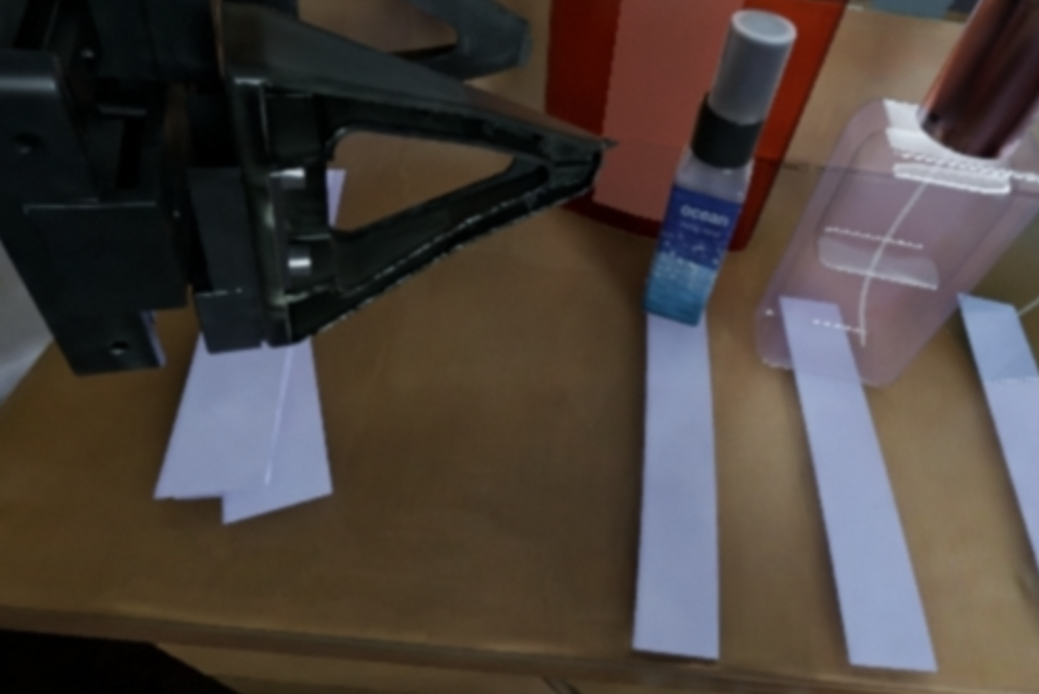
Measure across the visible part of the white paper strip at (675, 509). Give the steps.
Physical span ≈ 8.2 cm
Endpoints: (675, 323), (675, 654)
Apparent span = 654 − 323 = 331 px
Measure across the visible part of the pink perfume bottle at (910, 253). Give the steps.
Physical span ≈ 4.0 cm
Endpoints: (806, 203), (977, 285)
Apparent span = √((977 − 806)² + (285 − 203)²) = 190 px
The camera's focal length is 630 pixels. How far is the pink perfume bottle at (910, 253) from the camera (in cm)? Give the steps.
Depth = focal length × physical span ÷ apparent span = 630 × 4.0 ÷ 190 = 13.3 cm
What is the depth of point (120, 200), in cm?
8.7
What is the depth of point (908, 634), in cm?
13.0
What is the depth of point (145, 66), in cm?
10.2
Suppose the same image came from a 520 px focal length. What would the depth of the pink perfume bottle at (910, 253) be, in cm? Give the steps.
Depth = focal length × physical span ÷ apparent span = 520 × 4.0 ÷ 190 = 10.9 cm
